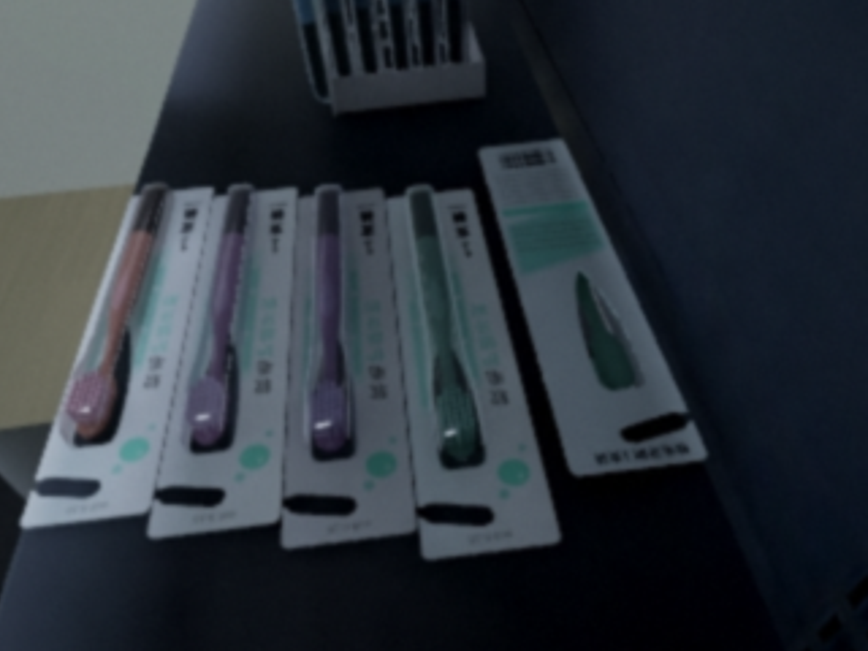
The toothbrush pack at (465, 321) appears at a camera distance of 32.5 centimeters.
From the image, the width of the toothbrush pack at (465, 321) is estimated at 5.1 centimeters.
